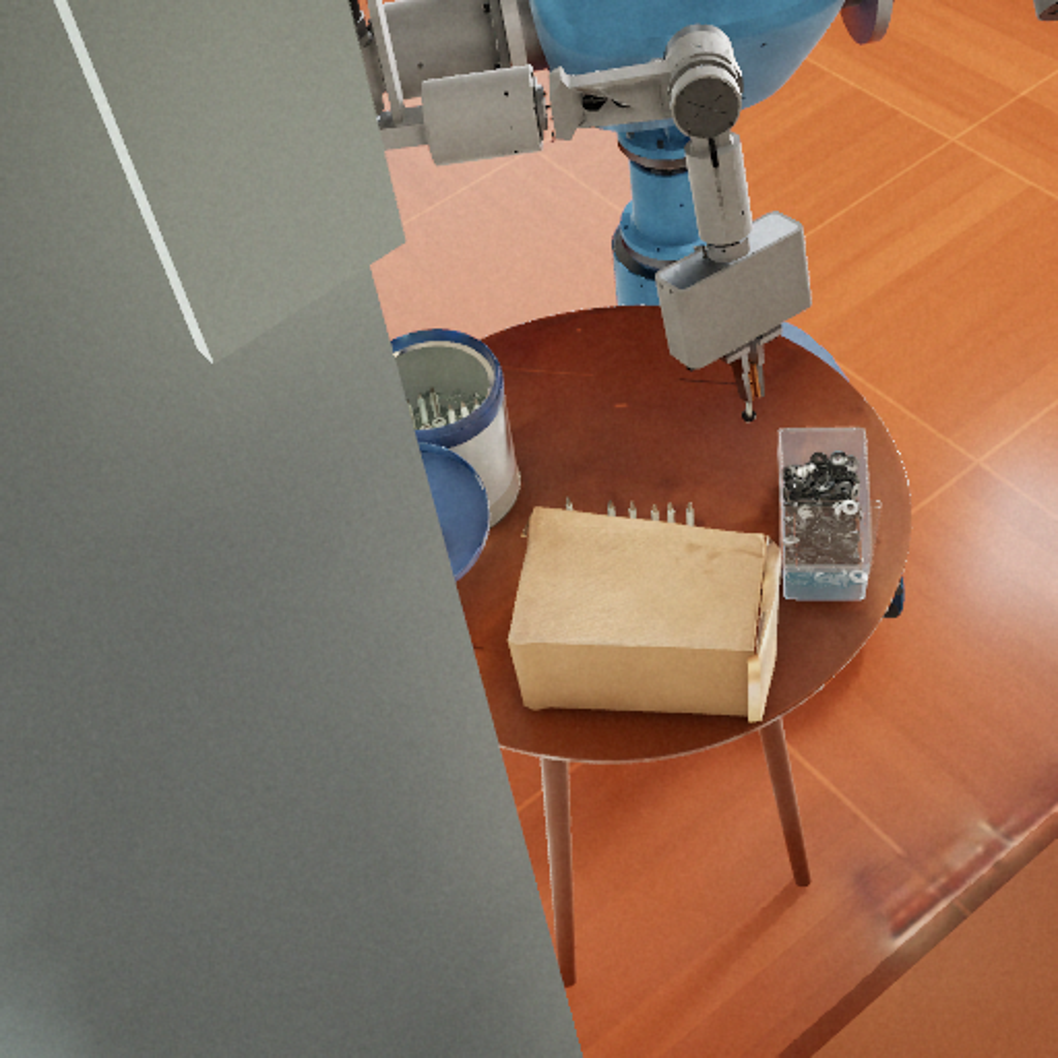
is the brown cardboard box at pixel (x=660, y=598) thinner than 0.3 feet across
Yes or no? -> no
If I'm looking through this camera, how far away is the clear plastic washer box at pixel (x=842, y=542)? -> around 4.0 feet
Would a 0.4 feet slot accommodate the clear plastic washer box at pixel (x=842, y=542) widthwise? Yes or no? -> yes
